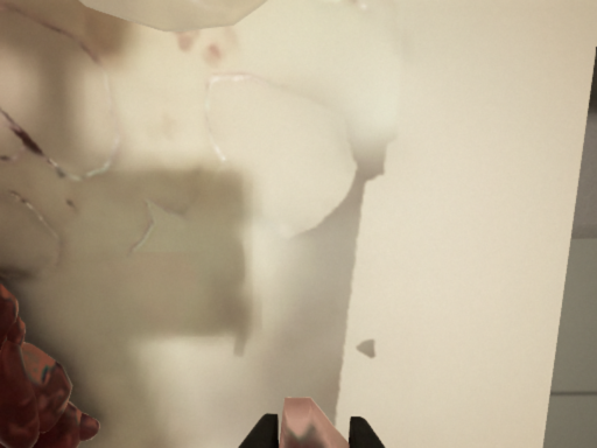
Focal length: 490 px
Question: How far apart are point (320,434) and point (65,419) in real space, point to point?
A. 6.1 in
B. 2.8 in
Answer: A. 6.1 in

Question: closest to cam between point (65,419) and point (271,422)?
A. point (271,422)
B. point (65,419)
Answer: A. point (271,422)

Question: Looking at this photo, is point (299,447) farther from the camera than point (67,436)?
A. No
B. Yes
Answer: A. No

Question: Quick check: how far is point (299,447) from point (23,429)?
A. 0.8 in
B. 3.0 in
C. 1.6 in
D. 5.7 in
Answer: D. 5.7 in

